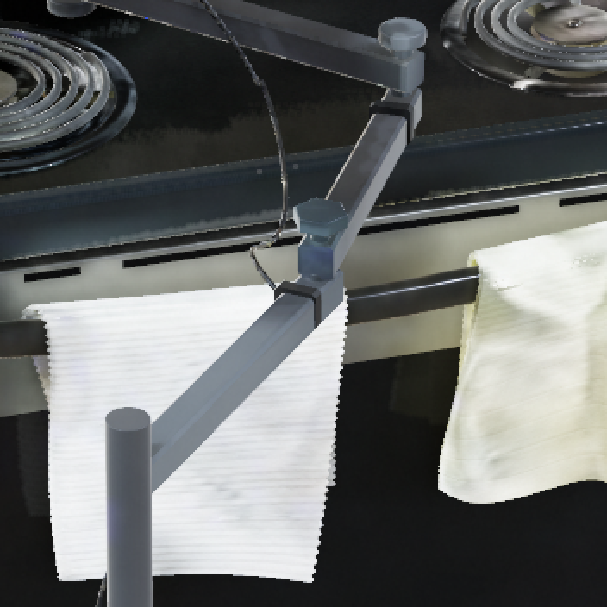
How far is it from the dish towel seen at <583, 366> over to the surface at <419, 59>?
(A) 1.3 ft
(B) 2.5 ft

A

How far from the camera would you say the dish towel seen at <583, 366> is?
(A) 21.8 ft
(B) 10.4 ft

B

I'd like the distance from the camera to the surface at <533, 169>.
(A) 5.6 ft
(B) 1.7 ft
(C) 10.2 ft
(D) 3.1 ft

C

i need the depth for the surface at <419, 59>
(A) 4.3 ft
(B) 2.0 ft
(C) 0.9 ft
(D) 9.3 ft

D

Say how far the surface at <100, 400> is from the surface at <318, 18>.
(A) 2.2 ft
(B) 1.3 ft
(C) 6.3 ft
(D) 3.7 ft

B

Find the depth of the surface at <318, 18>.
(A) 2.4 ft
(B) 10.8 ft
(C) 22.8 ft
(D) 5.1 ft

B

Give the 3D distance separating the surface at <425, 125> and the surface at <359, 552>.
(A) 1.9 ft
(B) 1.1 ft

B

